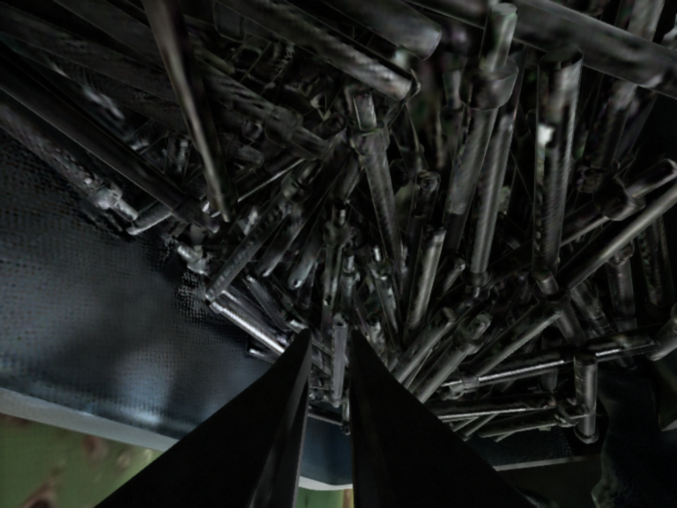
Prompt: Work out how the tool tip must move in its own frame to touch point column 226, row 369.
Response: 4.5 centimetres left, 2.9 centimetres down and 1.5 centimetres forward

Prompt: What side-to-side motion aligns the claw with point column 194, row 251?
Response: 5.2 centimetres left

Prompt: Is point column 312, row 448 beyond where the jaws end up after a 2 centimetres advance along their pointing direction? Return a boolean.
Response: true

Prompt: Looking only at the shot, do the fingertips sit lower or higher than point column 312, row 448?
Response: higher

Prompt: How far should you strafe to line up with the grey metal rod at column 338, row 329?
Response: 0.3 centimetres right

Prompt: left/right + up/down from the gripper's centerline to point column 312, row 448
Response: 1.3 centimetres left and 10.8 centimetres down

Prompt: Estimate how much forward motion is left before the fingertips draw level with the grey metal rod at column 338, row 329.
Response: 1.0 centimetres

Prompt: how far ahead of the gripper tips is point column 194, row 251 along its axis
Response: 2.6 centimetres

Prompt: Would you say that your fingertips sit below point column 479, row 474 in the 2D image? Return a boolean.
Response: false

